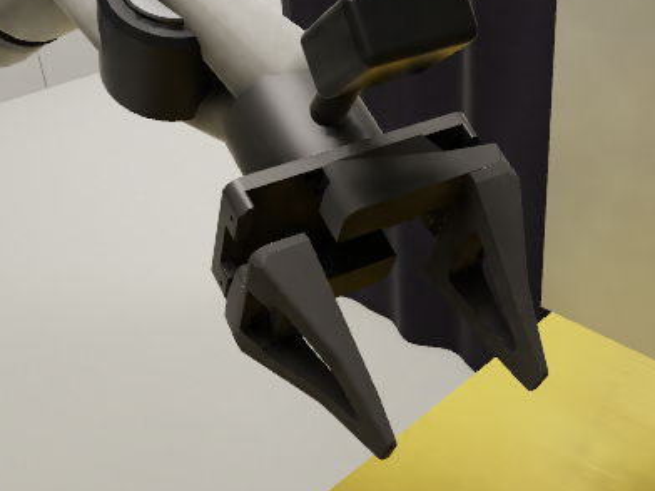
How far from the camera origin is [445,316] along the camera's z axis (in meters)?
1.805

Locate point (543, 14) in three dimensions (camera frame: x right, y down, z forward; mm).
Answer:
(308, -329, 1325)

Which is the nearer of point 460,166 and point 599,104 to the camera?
point 460,166

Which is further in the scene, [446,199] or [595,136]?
[595,136]

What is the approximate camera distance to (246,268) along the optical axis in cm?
32.8

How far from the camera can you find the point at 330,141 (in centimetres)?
34.5

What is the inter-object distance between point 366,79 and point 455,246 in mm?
99

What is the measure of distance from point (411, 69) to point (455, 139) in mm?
68

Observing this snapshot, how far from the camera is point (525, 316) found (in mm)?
334

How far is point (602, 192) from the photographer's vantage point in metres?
0.390

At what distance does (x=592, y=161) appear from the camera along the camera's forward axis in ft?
1.272

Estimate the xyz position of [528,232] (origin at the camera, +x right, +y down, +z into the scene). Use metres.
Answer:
(0.326, -0.020, 1.501)

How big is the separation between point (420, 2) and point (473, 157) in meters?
0.086

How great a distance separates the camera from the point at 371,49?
26.9 centimetres

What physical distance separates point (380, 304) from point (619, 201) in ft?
5.160

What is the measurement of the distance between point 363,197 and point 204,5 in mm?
100

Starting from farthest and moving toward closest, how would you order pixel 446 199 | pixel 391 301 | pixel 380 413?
pixel 391 301 > pixel 446 199 > pixel 380 413

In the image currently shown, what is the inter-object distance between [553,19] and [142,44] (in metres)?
1.058

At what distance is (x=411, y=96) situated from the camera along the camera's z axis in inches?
62.95

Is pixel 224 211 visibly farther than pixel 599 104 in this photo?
No

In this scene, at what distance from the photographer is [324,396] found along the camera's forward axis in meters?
0.331

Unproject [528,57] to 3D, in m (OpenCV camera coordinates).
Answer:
(0.297, -0.277, 1.374)

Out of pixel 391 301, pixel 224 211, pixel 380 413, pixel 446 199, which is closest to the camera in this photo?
pixel 380 413
